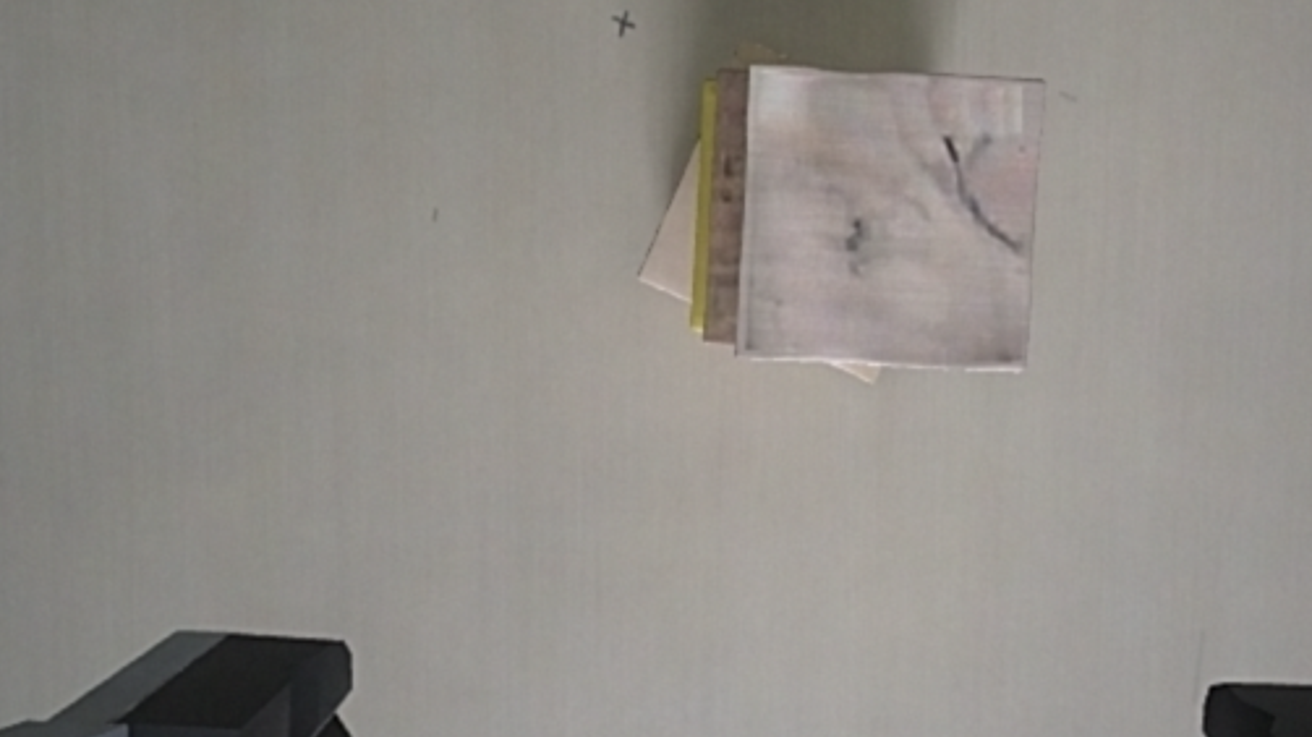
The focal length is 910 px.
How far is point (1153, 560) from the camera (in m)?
0.365
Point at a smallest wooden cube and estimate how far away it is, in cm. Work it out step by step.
Position in the image: (921, 197)
Edges: (882, 365), (897, 70)
Apparent size = sqrt((897 - 882)^2 + (365 - 70)^2) = 295 px
True size ≈ 4.0 cm
Distance from the camera = focal length * true size / apparent size = 910 * 4.0 / 295 = 12.3 cm
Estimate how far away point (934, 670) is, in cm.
36.6
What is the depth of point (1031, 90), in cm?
12.2
